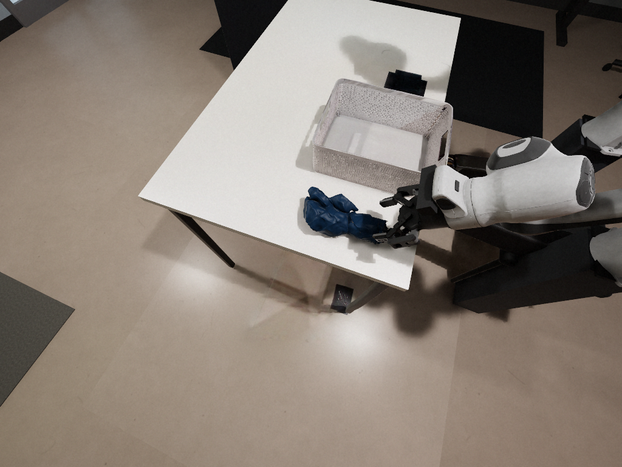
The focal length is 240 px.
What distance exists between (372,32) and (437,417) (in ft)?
5.811

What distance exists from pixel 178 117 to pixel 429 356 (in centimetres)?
234.5

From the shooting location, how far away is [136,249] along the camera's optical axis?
56.55 inches

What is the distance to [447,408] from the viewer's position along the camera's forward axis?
1.131 meters

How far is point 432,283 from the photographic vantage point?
53.93 inches

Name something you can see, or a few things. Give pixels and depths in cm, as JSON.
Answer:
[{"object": "grey container", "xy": [362, 163], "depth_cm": 63.7}]

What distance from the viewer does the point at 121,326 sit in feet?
4.144

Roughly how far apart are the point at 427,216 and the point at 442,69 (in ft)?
2.798

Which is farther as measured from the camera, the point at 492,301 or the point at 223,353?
the point at 223,353

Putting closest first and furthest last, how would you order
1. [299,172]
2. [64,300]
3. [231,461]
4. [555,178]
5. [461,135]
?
[555,178]
[299,172]
[231,461]
[64,300]
[461,135]

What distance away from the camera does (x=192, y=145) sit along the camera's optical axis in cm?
78.4

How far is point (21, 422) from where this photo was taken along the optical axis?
109.6 cm

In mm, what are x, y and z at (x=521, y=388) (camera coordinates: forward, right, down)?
(1166, 1026, 754)

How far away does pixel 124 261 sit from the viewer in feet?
4.612

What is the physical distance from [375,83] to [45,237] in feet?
6.679

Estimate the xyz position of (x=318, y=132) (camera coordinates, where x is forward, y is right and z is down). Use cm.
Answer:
(68.4, 2.2, -28.8)

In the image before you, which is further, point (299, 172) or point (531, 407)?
point (531, 407)

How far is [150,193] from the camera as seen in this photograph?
710 mm
